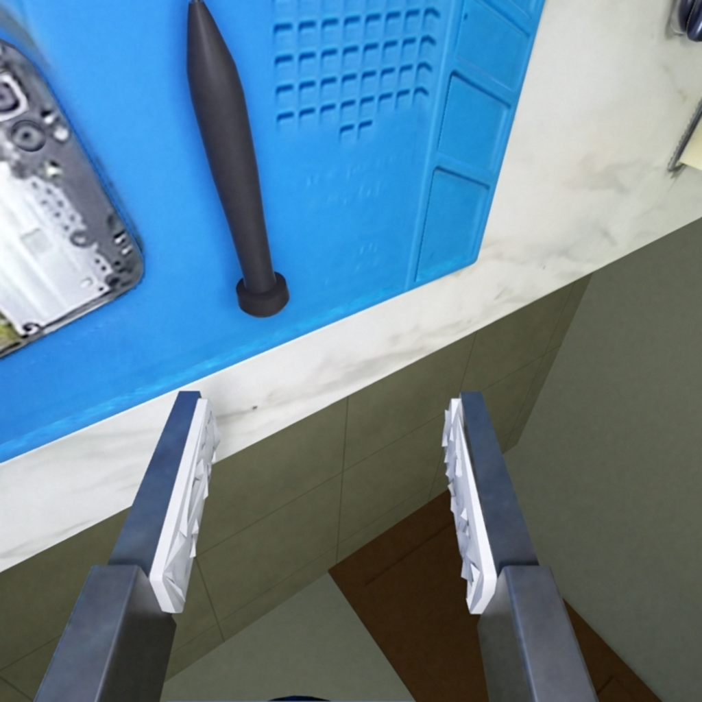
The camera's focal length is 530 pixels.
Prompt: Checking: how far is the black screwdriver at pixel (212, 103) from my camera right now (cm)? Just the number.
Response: 13.5

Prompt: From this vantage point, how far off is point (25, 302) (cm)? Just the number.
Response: 14.1

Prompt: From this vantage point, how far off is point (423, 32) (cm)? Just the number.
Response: 17.6

